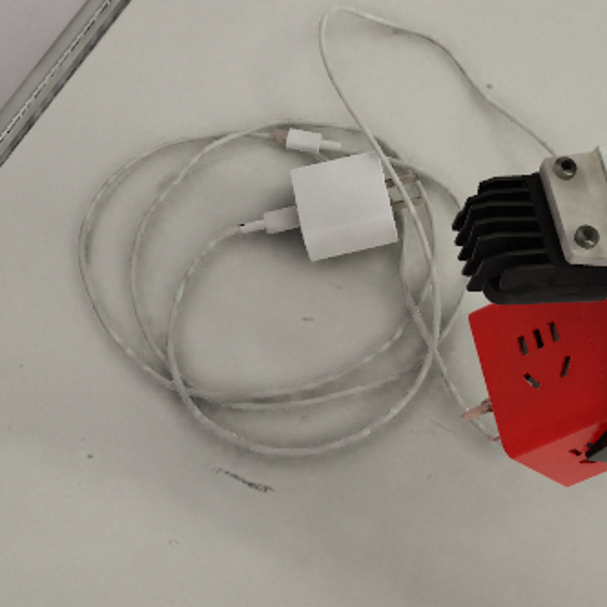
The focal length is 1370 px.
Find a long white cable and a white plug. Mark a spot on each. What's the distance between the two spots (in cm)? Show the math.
Long white cable: pixel (414, 312), depth ≈ 63.0 cm
White plug: pixel (330, 201), depth ≈ 63.0 cm
Offset across the image ≈ 6.4 cm
Depth offset = 63.0 - 63.0 = 0.0 cm
Distance = √(offset across the image² + depth offset²) = √(6.4² + 0.0²) = 6.4 cm
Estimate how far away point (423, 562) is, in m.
0.59
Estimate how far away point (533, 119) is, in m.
0.69
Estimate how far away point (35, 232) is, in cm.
64.8
